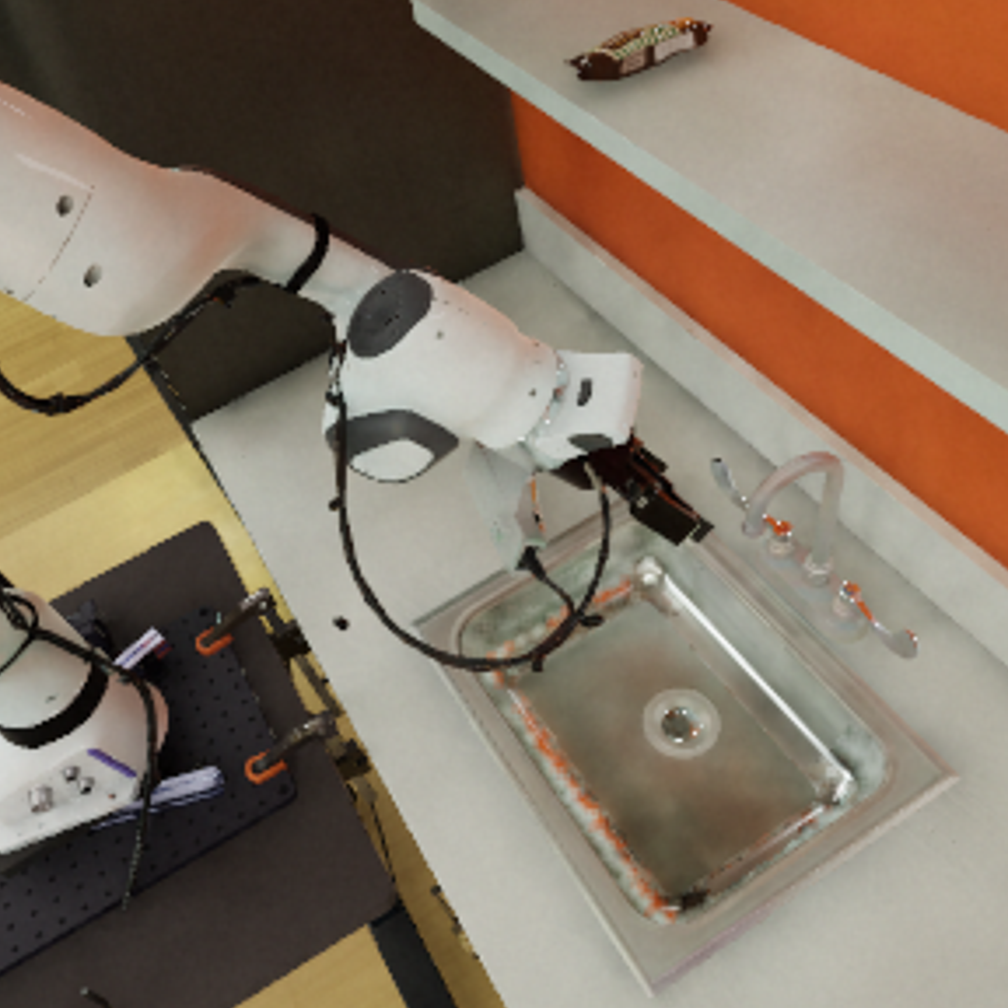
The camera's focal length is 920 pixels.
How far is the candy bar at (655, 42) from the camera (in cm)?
79.2
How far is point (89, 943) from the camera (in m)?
0.943
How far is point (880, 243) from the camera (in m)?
0.598
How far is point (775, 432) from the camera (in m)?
1.105
